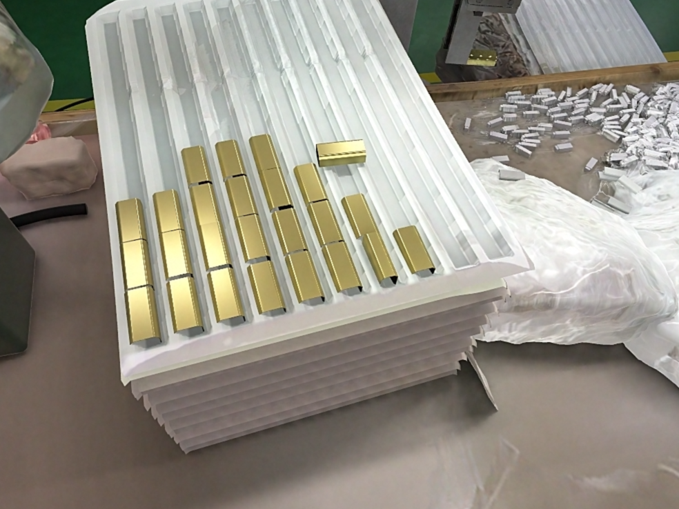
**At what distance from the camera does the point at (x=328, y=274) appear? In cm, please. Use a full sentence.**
The camera is separated from the point at (x=328, y=274) by 38.0 cm.

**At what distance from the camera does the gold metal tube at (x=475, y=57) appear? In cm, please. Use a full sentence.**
The camera is separated from the gold metal tube at (x=475, y=57) by 57.5 cm.

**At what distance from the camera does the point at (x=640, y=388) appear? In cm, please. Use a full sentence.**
The camera is separated from the point at (x=640, y=388) by 60.8 cm.

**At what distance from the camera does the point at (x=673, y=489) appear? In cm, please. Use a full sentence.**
The camera is separated from the point at (x=673, y=489) by 55.0 cm.

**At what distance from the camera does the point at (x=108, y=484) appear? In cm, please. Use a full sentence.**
The camera is separated from the point at (x=108, y=484) by 52.2 cm.

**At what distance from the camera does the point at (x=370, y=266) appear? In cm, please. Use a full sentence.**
The camera is separated from the point at (x=370, y=266) by 38.5 cm.

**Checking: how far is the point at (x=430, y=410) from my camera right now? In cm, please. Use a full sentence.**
Looking through the camera, the point at (x=430, y=410) is about 58.0 cm away.

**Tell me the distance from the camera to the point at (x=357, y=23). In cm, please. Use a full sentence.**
From where the picture was taken, the point at (x=357, y=23) is about 54.1 cm away.

